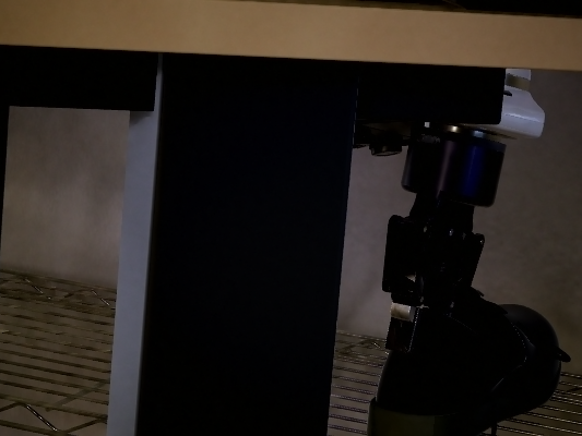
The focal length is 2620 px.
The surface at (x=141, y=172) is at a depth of 110.2 centimetres.
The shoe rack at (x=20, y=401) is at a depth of 208.5 centimetres.
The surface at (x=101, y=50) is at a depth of 107.2 centimetres.
